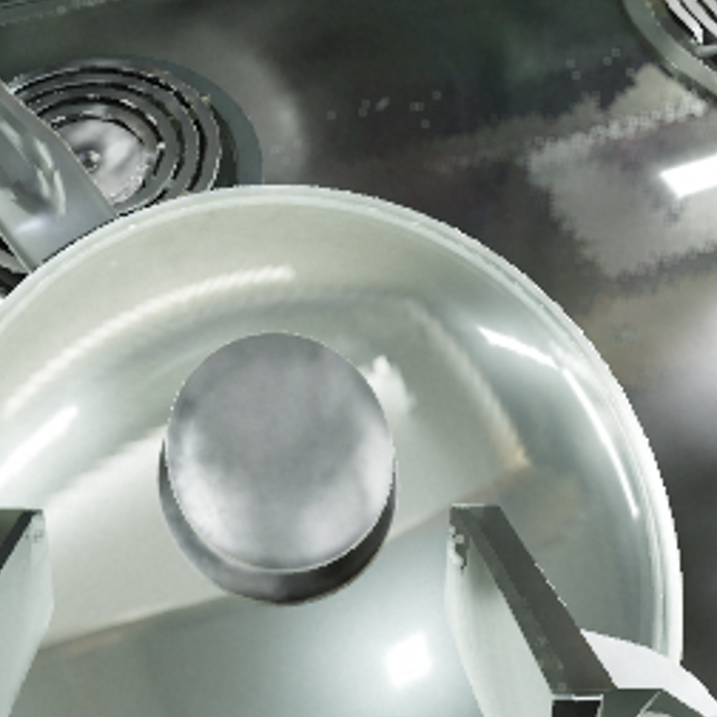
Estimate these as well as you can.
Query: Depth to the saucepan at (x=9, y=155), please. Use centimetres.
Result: 18.5 cm
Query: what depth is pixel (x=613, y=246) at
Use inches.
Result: 12.7 in
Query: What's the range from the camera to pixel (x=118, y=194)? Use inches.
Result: 11.2 in
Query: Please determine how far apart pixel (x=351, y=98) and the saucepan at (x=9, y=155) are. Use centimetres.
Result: 21.1 cm
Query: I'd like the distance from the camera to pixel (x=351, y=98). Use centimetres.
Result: 34.3 cm
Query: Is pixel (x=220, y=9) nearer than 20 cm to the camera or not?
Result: no
